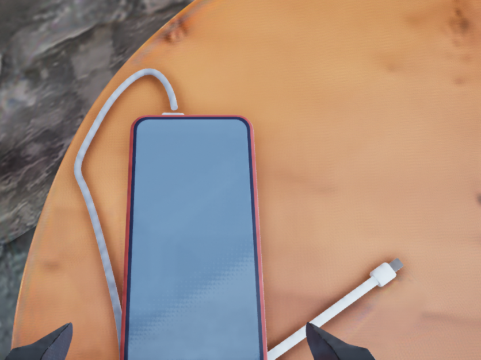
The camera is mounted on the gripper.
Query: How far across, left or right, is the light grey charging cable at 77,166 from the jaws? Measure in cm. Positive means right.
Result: -7.6
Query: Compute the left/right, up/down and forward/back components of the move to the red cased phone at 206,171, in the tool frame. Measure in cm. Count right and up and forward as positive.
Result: [1.1, 5.5, 8.0]
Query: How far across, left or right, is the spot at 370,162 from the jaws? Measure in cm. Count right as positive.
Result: 12.9
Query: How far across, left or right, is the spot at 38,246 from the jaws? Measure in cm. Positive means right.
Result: -9.9
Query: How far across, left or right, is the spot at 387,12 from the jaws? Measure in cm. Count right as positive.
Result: 16.1
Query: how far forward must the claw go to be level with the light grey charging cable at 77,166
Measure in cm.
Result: 12.0
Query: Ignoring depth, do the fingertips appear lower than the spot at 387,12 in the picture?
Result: yes
